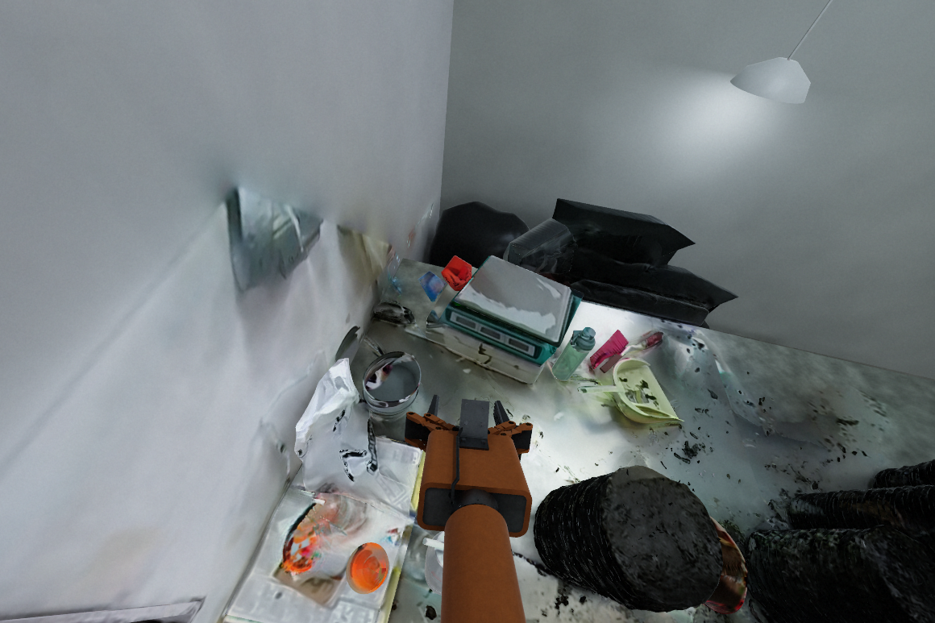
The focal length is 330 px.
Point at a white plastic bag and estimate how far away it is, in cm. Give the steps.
Position in the image: (344, 454)
Opposite edges: (302, 472), (375, 438)
Span in the image = √((375 − 302)² + (472 − 438)²) = 81 px
Physical span ≈ 19.6 cm
Distance from the camera = focal length × physical span / span in the image = 330 × 19.6 / 81 = 79.9 cm
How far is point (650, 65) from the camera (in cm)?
130.6
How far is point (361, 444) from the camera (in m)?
0.873
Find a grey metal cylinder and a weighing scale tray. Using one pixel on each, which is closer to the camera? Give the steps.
Grey metal cylinder: pixel (388, 397), depth ≈ 91.1 cm
Weighing scale tray: pixel (493, 294), depth ≈ 100.3 cm
Depths: 91.1 < 100.3
Closer to the camera: grey metal cylinder
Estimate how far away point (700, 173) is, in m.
1.560
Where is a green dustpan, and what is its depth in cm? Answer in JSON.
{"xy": [630, 397], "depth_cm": 109.7}
